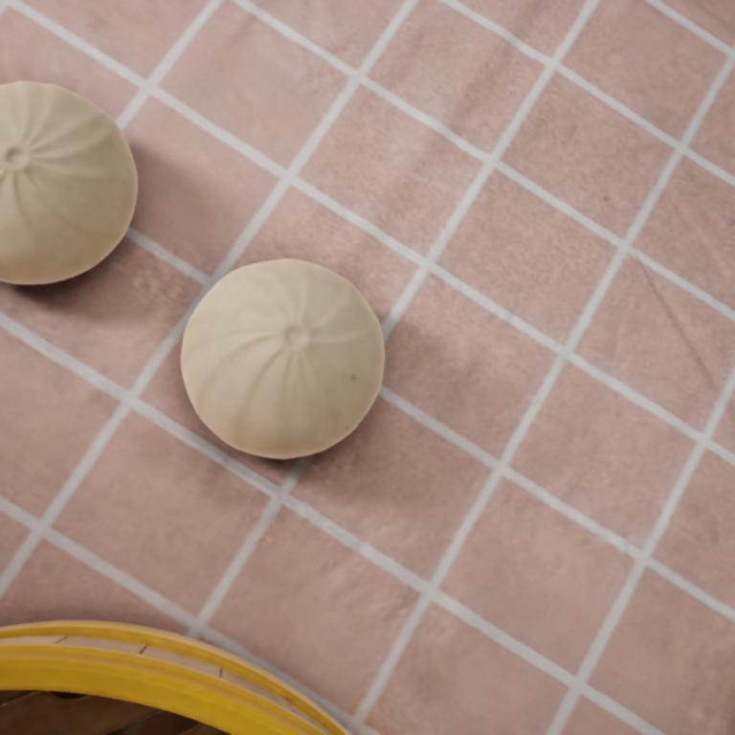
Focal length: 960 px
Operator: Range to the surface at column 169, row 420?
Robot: 253mm, roughly.
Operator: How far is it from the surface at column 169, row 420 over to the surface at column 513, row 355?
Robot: Roughly 98mm in a straight line.
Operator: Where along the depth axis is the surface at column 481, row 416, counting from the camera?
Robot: Estimated at 269mm.
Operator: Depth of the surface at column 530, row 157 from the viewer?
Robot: That's 289mm.
